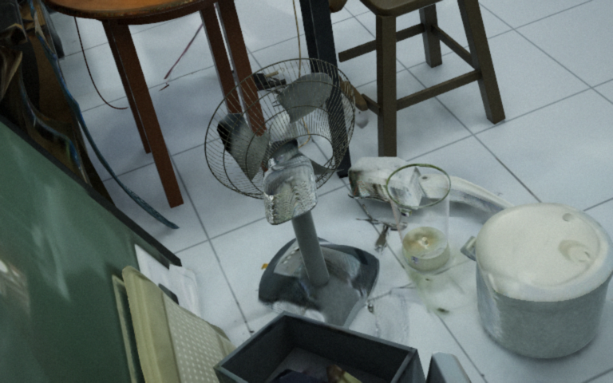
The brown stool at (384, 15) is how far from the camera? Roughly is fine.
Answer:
~196 cm.
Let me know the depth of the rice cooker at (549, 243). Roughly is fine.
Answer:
~157 cm.
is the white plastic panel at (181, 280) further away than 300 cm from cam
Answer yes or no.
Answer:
No.
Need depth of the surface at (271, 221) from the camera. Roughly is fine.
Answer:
~156 cm.
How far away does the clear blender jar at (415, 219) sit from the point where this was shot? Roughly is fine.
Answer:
~175 cm.
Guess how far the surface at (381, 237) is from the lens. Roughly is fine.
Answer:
~198 cm.
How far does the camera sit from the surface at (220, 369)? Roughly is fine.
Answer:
~137 cm.
